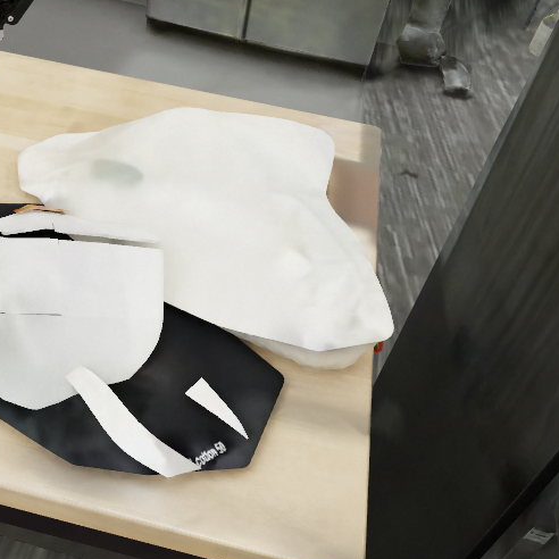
<question>Depth reading at the spot at pixel (103, 78)? I need it in metres.</question>
<answer>The spot at pixel (103, 78) sits about 0.98 m away.</answer>
<question>Identify whichever of the spot at pixel (495, 352) and the spot at pixel (440, 551) lies farther from the camera.</question>
<answer>The spot at pixel (440, 551) is farther.</answer>
<question>The spot at pixel (399, 517) is further than the spot at pixel (550, 430) by how much? I need it in metres.</question>
<answer>That's about 0.46 m.</answer>
<question>Guess how far the spot at pixel (445, 526) is from the lens. I need it in metres.</question>
<answer>The spot at pixel (445, 526) sits about 1.28 m away.</answer>
